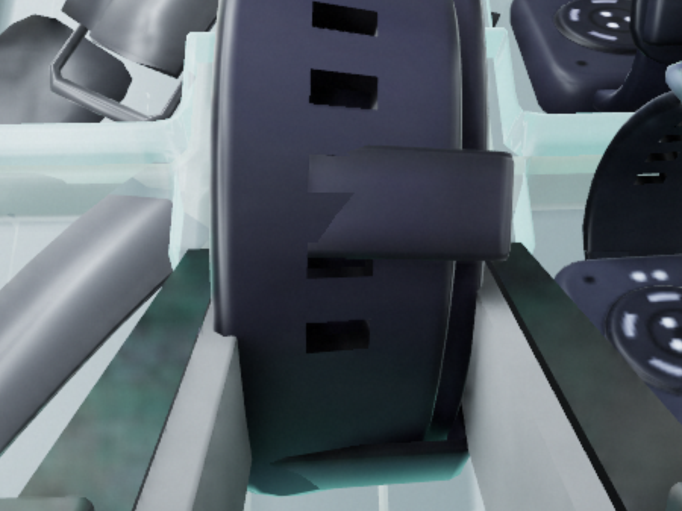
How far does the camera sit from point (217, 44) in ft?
0.186

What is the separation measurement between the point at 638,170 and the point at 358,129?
0.096m

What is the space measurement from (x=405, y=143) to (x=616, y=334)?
85 mm

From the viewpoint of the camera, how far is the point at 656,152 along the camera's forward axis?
5.17 inches

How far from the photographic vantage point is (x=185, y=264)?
0.070m

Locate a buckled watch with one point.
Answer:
[409, 220]

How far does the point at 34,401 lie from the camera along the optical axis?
122 millimetres

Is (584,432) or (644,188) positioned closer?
(584,432)

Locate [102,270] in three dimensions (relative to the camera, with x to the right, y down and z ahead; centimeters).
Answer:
(-4.3, 0.3, 13.3)

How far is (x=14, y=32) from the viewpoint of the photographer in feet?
0.543

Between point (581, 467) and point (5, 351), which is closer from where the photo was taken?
point (581, 467)

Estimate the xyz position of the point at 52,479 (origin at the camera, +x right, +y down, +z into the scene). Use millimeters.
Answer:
(-16, 12, 40)

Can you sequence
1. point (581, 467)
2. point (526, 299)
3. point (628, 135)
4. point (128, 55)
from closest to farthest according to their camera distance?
point (581, 467)
point (526, 299)
point (628, 135)
point (128, 55)

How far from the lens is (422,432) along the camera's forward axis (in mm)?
68

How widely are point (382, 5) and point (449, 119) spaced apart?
0.012 metres

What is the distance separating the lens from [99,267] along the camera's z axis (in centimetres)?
13.3

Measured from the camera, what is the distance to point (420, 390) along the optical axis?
6.4 cm

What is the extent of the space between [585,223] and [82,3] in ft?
0.395
